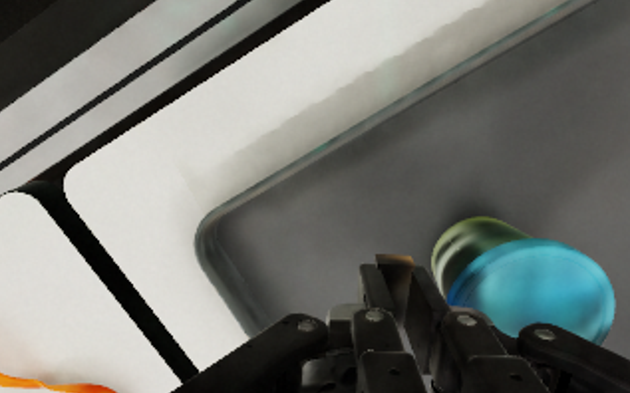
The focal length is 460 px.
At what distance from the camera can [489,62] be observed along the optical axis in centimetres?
25.0

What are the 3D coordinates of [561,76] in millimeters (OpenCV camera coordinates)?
(126, -58, 253)

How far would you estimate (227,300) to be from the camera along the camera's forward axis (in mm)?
257

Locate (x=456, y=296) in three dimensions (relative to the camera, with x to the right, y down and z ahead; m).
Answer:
(0.061, 0.047, 0.200)

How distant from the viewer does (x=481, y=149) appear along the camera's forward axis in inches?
10.28

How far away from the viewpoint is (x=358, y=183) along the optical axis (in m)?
0.265

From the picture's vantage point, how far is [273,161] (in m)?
0.264

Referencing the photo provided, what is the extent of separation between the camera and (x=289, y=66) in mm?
252

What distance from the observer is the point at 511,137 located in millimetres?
260

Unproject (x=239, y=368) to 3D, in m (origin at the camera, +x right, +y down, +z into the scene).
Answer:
(-0.017, 0.039, 0.096)

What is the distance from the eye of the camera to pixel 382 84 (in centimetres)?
25.5

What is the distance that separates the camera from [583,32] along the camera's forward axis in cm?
24.8
